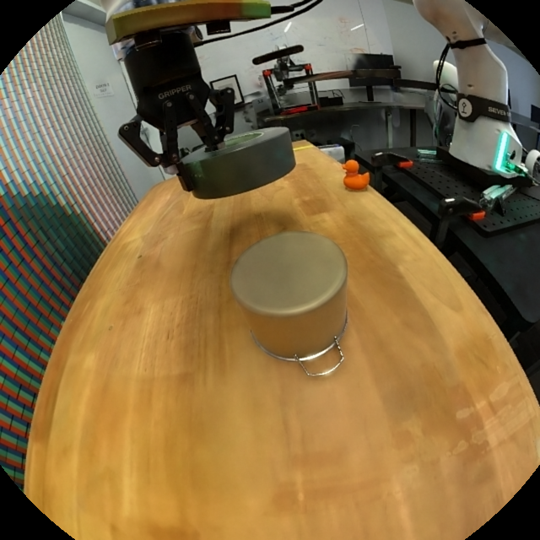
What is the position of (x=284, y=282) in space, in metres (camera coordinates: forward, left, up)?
(0.158, -0.010, -0.008)

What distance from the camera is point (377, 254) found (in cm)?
25.1

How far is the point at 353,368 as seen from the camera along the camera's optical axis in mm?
166

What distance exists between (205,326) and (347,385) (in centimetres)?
15.1

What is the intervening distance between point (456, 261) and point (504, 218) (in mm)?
1115

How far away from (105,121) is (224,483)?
5.830 ft

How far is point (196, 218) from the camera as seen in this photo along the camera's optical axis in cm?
42.9

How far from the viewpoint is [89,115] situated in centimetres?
63.6

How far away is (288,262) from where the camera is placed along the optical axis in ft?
0.563

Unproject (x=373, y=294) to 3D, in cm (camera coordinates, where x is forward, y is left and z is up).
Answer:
(21.3, -10.3, -2.5)

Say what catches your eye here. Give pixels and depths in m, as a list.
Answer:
- filament printer (302, 107): 1.468 m
- orange toy duck (353, 175): 0.363 m
- metal container (299, 292): 0.149 m

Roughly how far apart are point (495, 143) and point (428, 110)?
1.067m

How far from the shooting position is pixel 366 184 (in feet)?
1.182

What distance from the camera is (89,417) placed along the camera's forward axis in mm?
162

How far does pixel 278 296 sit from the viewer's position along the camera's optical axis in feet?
0.492

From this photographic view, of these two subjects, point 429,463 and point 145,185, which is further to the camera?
point 145,185

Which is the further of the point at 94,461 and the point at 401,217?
the point at 401,217
